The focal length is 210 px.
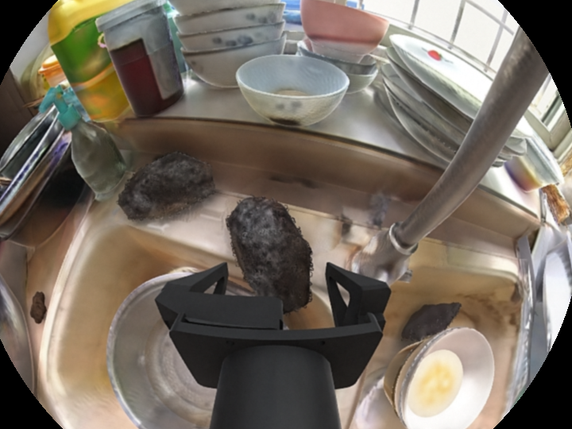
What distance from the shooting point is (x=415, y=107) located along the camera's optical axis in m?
0.16

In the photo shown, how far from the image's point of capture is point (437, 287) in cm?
25.6

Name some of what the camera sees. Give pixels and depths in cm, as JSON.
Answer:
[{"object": "cylindrical plastic container", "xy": [139, 66], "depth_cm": 15.7}, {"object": "small white bowl", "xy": [274, 79], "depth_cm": 21.5}, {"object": "steel tap spout", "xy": [481, 149], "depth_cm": 5.8}]

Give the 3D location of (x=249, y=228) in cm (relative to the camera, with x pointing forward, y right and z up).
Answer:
(17.5, -3.0, -1.2)

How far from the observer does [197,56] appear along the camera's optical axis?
18.0 cm

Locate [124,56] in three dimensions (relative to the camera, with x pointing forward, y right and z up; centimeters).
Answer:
(13.7, -18.0, 17.9)

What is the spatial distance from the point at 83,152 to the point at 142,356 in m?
0.30

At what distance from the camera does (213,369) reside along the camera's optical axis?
89 millimetres

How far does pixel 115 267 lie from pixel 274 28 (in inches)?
16.32

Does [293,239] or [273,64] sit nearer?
[293,239]

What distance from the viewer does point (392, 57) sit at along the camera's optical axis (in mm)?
183

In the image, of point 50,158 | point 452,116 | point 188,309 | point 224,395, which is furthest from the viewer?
point 50,158

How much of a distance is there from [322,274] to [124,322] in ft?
0.89

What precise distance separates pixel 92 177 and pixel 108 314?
228mm

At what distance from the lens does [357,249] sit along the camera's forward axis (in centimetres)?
21.1

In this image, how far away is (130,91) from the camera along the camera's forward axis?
0.18 meters

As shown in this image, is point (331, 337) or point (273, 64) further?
point (273, 64)

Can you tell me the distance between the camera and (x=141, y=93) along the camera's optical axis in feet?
0.61
